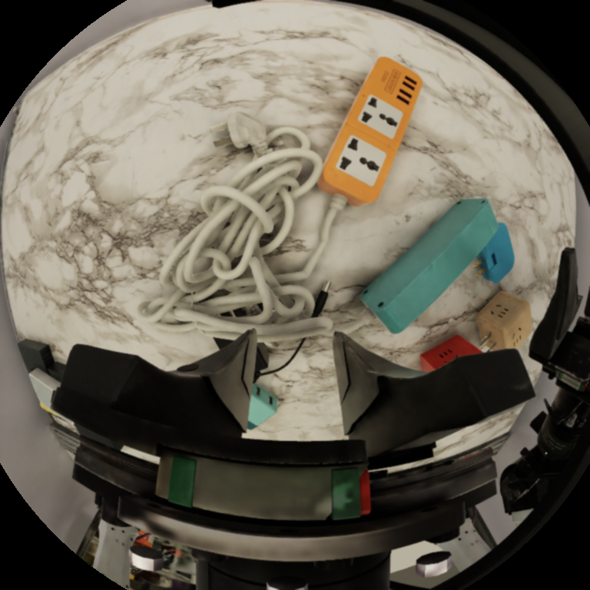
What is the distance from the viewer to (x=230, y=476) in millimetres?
23

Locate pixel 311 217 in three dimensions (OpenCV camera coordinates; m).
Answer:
(0.015, -0.069, 0.200)

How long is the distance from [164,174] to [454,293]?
0.334 metres

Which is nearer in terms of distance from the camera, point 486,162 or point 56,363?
point 486,162

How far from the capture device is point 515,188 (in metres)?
0.191

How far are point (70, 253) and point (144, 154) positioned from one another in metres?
0.157

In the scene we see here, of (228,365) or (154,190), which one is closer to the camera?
(228,365)

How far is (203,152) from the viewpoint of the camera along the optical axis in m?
0.177

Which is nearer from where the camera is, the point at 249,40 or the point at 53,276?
the point at 249,40

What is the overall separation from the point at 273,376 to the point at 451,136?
33.7 centimetres

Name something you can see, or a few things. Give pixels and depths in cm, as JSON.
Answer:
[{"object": "teal power strip", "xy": [460, 243], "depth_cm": 16.0}, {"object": "beige cube socket", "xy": [494, 319], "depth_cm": 20.2}, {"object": "coiled white cable", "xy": [254, 219], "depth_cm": 17.1}, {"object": "orange power strip", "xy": [397, 88], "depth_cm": 13.8}]

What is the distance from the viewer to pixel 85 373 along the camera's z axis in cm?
3.0

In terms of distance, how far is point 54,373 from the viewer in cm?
20.8

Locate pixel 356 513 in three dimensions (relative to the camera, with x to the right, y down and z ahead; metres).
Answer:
(0.007, 0.027, 0.019)

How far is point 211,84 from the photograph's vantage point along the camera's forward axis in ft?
0.509

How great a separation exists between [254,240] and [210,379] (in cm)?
12.4

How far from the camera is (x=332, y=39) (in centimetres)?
14.2

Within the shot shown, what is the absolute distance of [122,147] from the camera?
0.166 m
